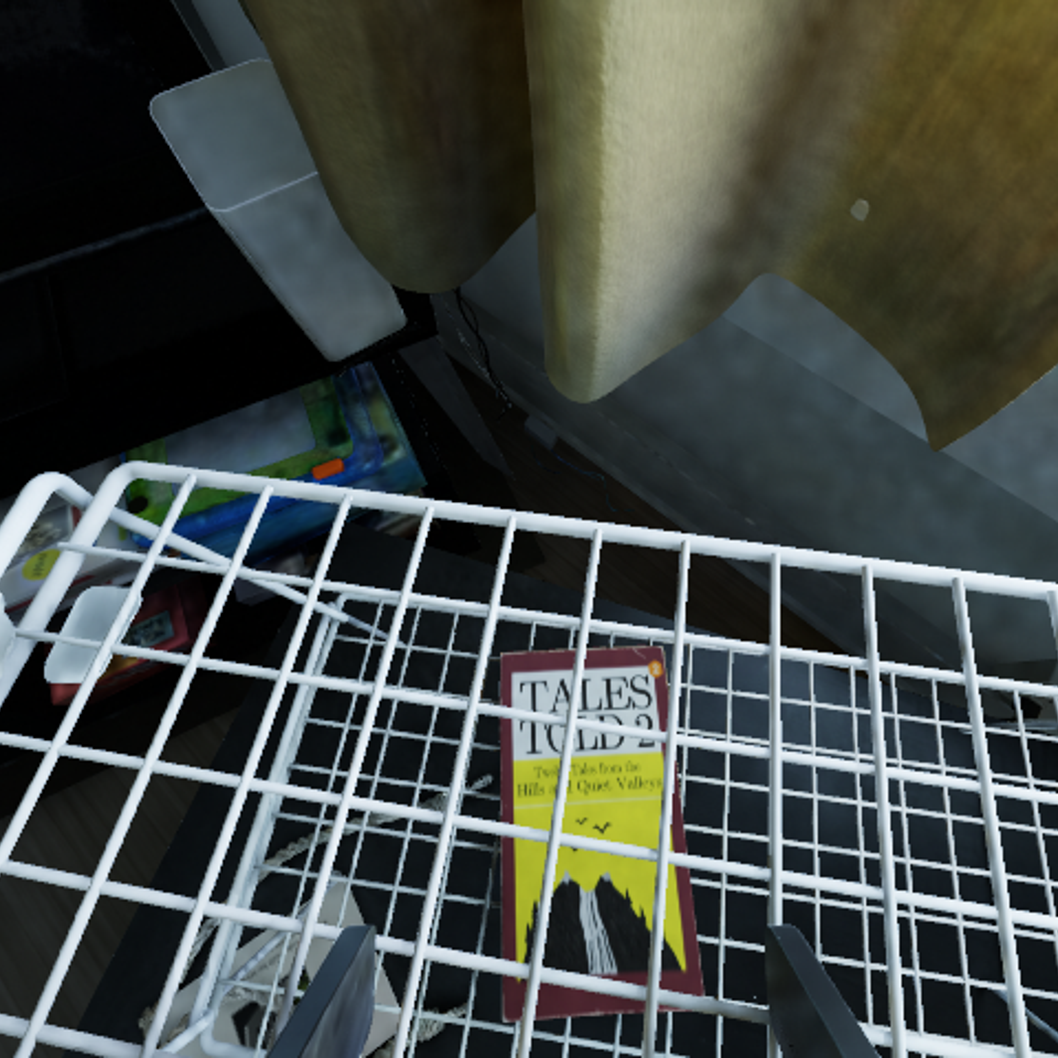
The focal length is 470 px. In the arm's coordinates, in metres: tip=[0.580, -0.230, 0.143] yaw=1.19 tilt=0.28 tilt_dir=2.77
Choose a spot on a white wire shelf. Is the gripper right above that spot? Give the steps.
White wire shelf: pixel (80, 651)
Where the gripper would land: (569, 795)
Gap right in the image ≈ -0.140 m
Gap up in the image ≈ 0.066 m
Image right, in the arm's axes = (cos(yaw), sin(yaw)) = (cos(1.19), sin(1.19)) = (0.372, 0.928)
Image up, in the arm's axes = (-sin(yaw), cos(yaw)) = (-0.928, 0.372)
Move = gap right * image right + gap up * image up = -0.140 * (0.372, 0.928) + 0.066 * (-0.928, 0.372) = (-0.113, -0.105) m
New position = tip + move = (0.580, -0.230) + (-0.113, -0.105) = (0.467, -0.335) m
Distance to move = sqrt((-0.113)^2 + (-0.105)^2) = 0.154 m
Lined up (within 0.02 m)? 0.154 >= 0.02, so no
